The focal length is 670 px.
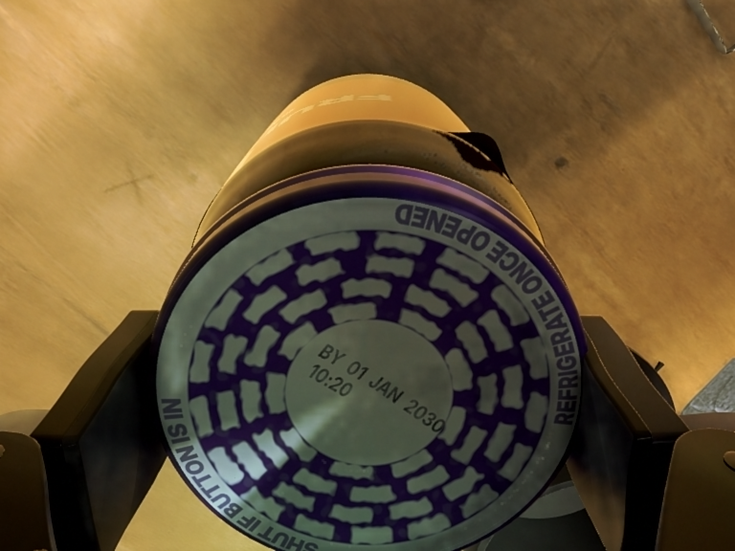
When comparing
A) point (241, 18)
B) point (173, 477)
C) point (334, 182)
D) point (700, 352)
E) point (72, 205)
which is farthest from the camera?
point (173, 477)

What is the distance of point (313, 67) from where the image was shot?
0.217 m

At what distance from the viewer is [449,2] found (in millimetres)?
210

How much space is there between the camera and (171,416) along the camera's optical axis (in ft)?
0.326

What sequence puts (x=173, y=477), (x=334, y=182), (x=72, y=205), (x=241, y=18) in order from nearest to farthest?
(x=334, y=182) < (x=241, y=18) < (x=72, y=205) < (x=173, y=477)

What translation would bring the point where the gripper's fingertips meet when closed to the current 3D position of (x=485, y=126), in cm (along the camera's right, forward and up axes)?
(4.0, 10.3, 6.2)

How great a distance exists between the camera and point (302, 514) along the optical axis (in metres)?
0.107

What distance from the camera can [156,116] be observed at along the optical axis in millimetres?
223

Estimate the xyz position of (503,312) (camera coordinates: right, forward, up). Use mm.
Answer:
(19, 94, -5)

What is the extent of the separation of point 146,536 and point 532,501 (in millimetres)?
236

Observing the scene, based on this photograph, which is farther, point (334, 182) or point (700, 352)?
point (700, 352)

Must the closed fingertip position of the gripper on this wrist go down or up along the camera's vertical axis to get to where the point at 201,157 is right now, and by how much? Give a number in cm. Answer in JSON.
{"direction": "up", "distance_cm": 5.3}

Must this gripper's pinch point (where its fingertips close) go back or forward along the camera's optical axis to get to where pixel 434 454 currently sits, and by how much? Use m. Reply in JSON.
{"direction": "back", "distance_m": 0.017}

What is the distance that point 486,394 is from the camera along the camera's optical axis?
0.100 meters

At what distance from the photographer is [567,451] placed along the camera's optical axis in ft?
0.334

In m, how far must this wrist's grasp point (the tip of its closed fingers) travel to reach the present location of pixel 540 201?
0.134

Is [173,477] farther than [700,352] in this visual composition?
Yes

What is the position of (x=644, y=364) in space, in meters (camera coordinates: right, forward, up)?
(0.106, 0.256, -0.034)

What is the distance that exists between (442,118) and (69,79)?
0.457 feet

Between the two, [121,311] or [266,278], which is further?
[121,311]

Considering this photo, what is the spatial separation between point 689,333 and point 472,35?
0.139m

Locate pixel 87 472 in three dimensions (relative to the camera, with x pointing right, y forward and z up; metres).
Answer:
(-0.033, 0.079, -0.023)

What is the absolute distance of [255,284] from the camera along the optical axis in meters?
0.093

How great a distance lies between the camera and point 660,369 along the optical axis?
0.859ft

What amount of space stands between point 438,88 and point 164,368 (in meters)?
0.153

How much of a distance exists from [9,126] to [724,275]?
0.841ft

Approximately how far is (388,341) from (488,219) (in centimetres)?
2.3
